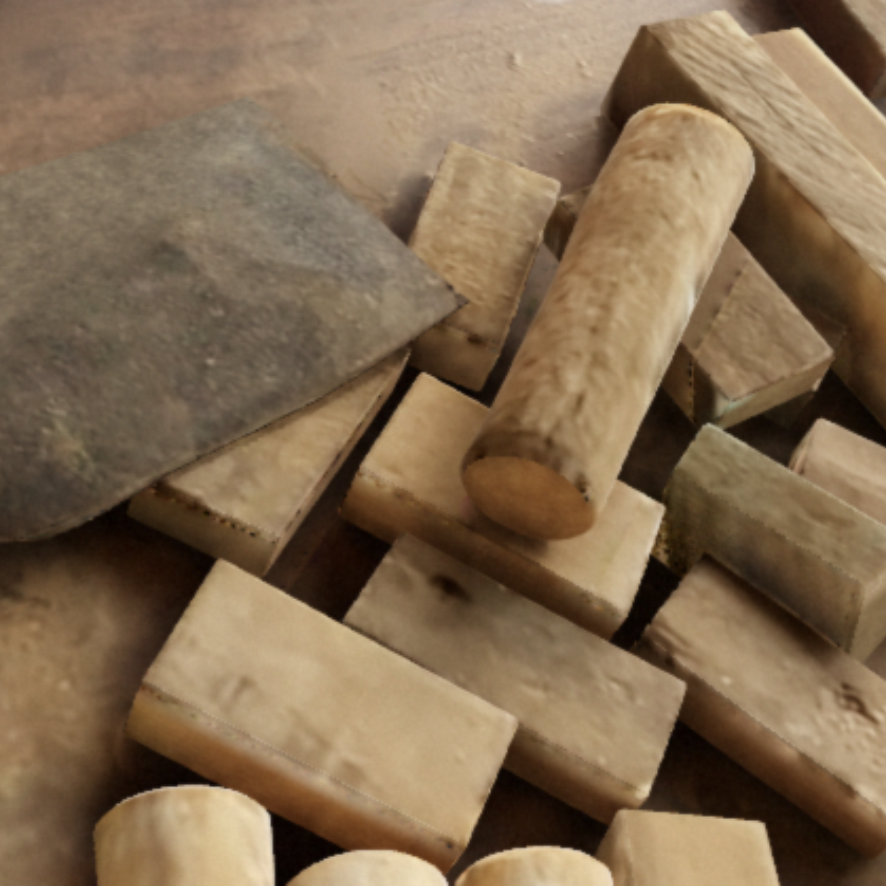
Find the true width of the long wooden cylinder seen at (607, 360).
Answer:
I'd estimate 2.1 cm.
What's the camera depth reading for the block seen at (339, 713)?
Answer:
Roughly 24.0 cm from the viewpoint.
What distance separates the long wooden cylinder seen at (607, 360) from the block seen at (339, 713)?
Answer:
Approximately 6.4 cm.
Range to the long wooden cylinder seen at (607, 360)?
Answer:
That's 26.5 cm.
